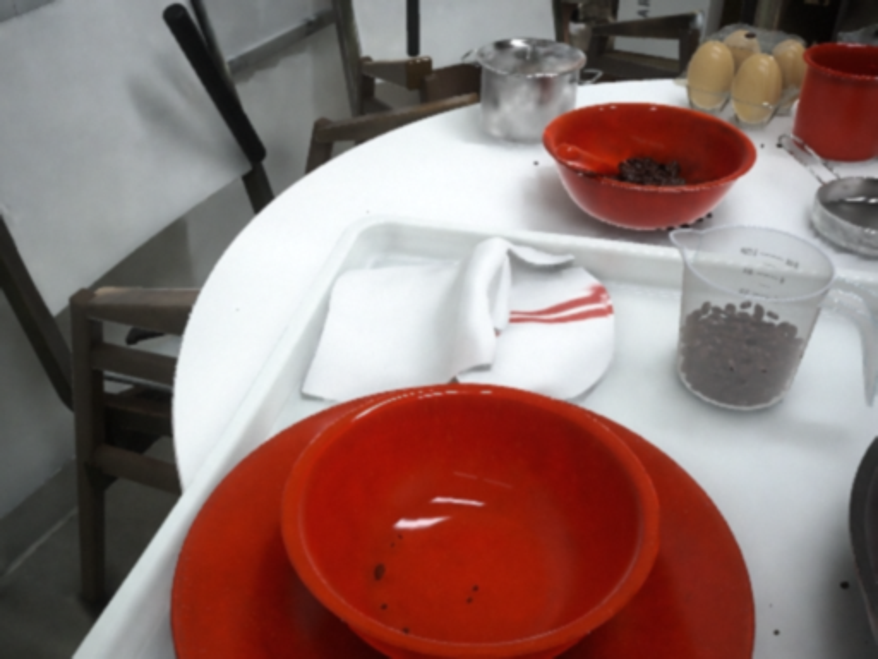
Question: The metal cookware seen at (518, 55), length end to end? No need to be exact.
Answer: ~4 inches

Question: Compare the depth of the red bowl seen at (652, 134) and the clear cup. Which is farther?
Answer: The red bowl

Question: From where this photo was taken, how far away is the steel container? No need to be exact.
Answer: ~34 inches

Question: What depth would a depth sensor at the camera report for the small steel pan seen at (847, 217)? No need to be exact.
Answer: ~30 inches

